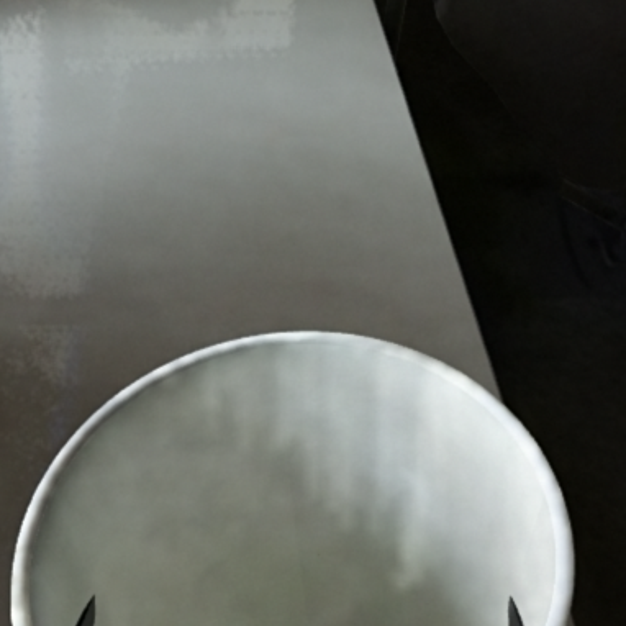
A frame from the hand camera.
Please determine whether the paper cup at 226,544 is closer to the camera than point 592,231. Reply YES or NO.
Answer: YES
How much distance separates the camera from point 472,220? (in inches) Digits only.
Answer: 78.8
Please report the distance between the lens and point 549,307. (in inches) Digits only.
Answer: 69.8
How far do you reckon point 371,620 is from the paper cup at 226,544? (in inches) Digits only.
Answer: 1.7
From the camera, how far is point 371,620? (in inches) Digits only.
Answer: 8.9
